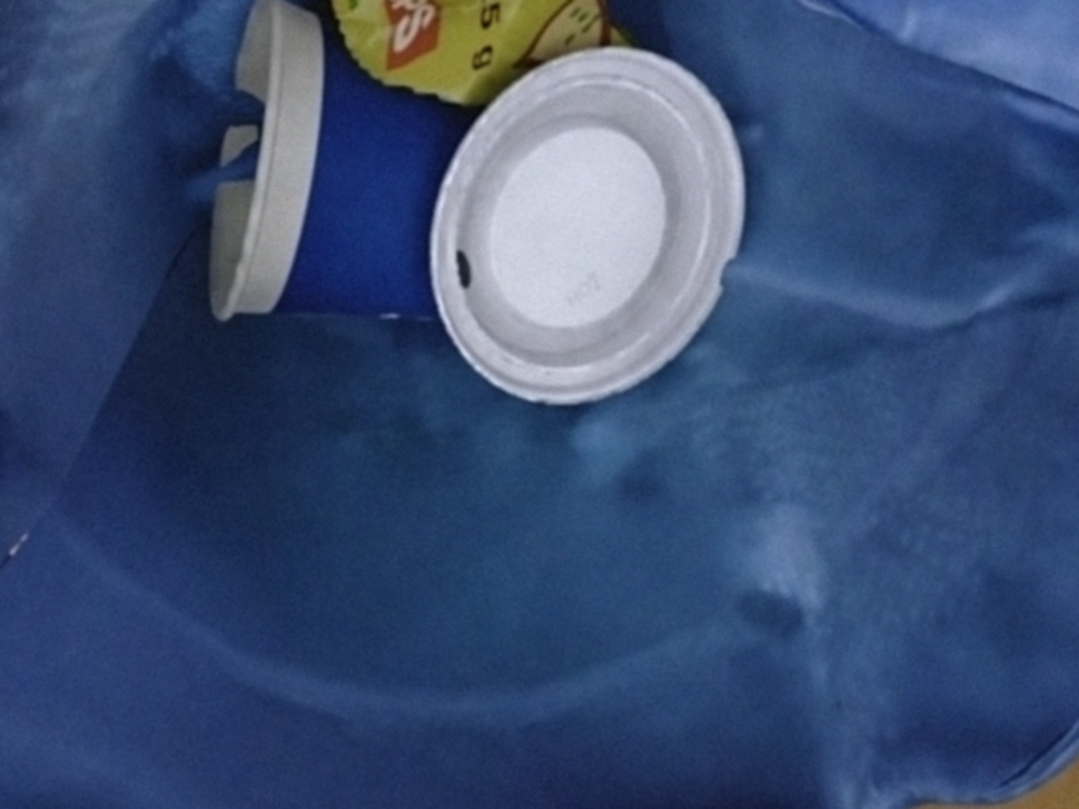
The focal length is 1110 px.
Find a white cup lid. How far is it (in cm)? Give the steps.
Position in the image: (600, 268)
Edges: (519, 396), (653, 54)
Apparent span = √((653 − 519)² + (396 − 54)²) = 367 px
Actual span ≈ 9.2 cm
Depth = focal length × actual span ÷ apparent span = 1110 × 9.2 ÷ 367 = 27.8 cm
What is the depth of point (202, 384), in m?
0.308
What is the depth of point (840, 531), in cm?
24.2
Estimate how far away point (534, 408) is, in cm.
34.5
